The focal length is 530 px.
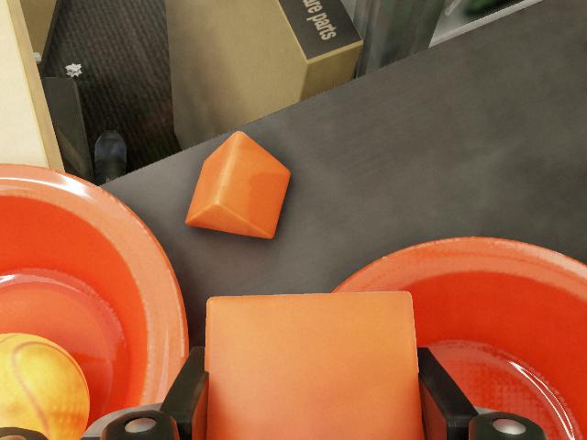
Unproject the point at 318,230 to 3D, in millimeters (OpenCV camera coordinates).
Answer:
(13, 5, 275)

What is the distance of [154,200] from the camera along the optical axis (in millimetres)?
281

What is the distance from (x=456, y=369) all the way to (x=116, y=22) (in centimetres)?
121.2

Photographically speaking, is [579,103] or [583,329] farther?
[579,103]

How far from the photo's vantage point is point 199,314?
0.852ft

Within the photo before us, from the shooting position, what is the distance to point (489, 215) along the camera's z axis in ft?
0.911

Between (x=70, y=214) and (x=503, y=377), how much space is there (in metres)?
0.210

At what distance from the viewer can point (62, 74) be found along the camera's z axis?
1.175 meters

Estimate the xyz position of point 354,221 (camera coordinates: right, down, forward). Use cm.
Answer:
(3.2, 0.1, 27.7)

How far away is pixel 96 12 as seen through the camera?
1236 millimetres

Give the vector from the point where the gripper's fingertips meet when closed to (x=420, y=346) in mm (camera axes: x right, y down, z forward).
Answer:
(56, 18, 117)

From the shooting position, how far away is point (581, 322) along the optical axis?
0.219 meters

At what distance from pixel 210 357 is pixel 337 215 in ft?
0.563

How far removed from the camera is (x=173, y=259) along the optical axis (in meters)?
0.270

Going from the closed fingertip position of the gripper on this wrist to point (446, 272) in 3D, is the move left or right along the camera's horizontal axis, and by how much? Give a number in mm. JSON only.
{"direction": "right", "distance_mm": 58}

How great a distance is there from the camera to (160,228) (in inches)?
10.86

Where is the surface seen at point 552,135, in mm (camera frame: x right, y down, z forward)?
(144, -47, 295)

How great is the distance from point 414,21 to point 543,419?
277 millimetres

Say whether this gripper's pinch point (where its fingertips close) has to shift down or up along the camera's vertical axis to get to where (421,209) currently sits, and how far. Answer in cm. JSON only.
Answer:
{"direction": "up", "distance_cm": 4.7}

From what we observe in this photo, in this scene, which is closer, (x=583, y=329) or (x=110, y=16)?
(x=583, y=329)

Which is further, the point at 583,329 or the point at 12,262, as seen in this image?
the point at 12,262

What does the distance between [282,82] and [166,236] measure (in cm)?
22.8

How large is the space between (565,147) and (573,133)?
0.011 metres

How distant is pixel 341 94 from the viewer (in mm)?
304

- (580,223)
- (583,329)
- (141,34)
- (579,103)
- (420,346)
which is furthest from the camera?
(141,34)

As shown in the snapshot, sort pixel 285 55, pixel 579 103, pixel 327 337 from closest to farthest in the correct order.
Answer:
1. pixel 327 337
2. pixel 579 103
3. pixel 285 55

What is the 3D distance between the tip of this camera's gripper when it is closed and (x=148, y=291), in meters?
0.101
